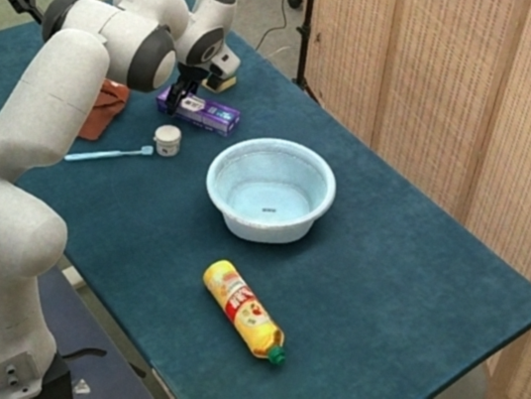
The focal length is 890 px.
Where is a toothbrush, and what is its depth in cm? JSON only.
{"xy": [147, 151], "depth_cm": 191.9}
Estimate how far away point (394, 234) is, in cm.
183.2
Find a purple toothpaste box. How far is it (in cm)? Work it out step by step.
Pixel: (199, 107)
Opposite edges: (203, 128), (213, 101)
Apparent span = sqrt((213 - 203)^2 + (128 - 101)^2) = 29 px
Actual span: about 6.9 cm
Depth = focal length * actual span / apparent span = 890 * 6.9 / 29 = 211.8 cm
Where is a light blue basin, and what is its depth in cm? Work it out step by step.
Pixel: (272, 181)
Opposite edges: (208, 190), (335, 190)
Apparent span = 335 - 208 = 127 px
Actual span: about 25.4 cm
Depth = focal length * actual span / apparent span = 890 * 25.4 / 127 = 178.0 cm
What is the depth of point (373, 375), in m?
1.558
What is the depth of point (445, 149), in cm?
270.9
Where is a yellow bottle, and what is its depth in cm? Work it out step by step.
Pixel: (229, 294)
Opposite edges: (229, 318), (256, 298)
Apparent span = sqrt((256 - 229)^2 + (318 - 298)^2) = 34 px
Actual span: about 5.8 cm
Depth = focal length * actual span / apparent span = 890 * 5.8 / 34 = 151.8 cm
